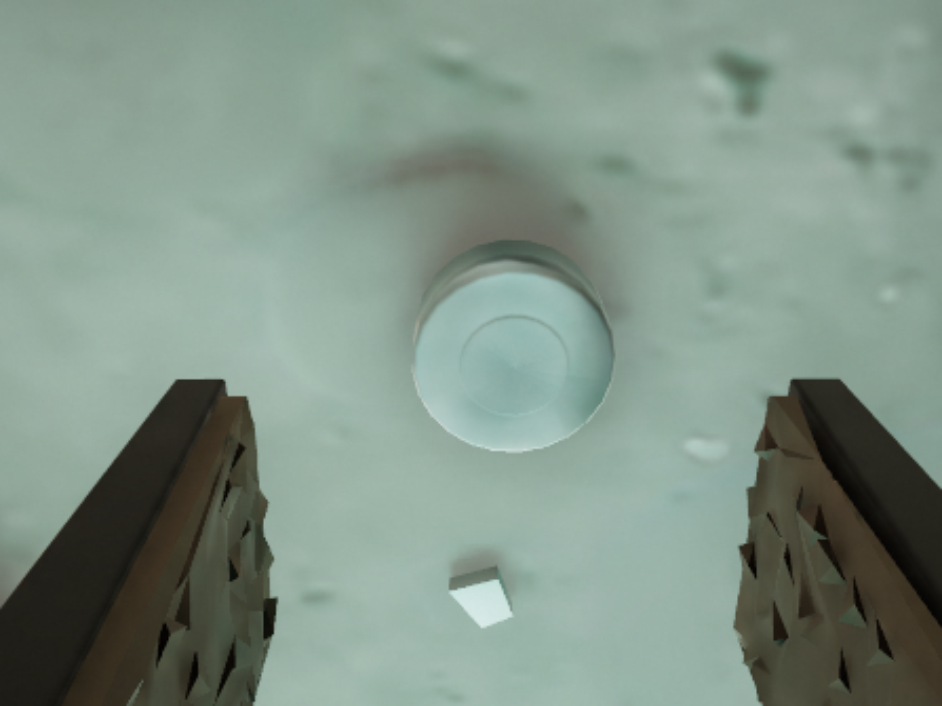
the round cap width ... 0.9 in
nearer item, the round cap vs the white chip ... the round cap
